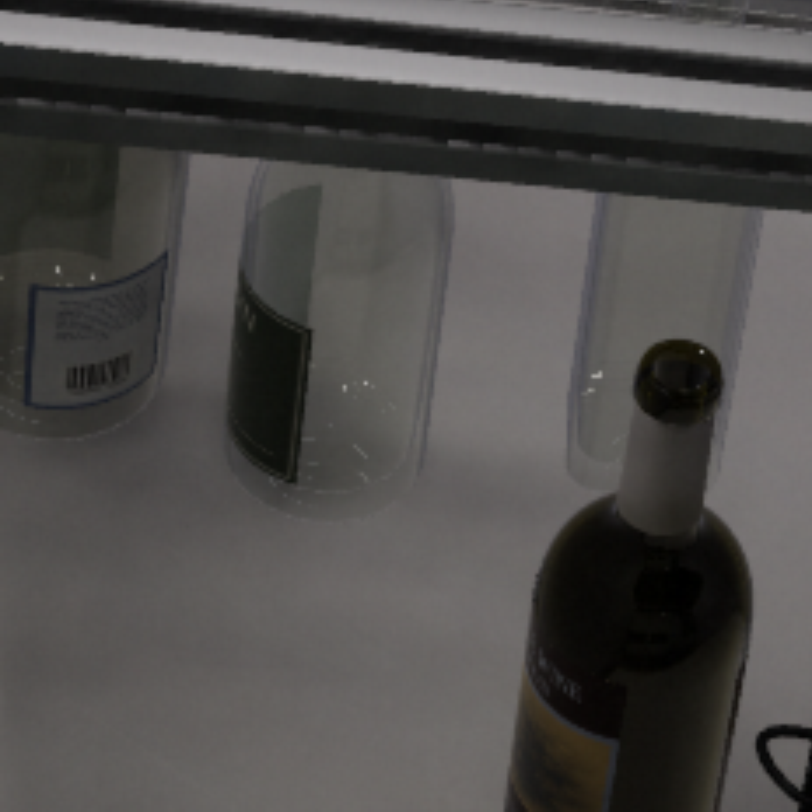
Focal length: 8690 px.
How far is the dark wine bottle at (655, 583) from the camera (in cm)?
296.4
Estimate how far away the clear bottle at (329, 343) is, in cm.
319.1
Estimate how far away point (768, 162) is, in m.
2.00
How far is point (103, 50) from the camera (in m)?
1.97
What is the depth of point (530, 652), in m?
2.97
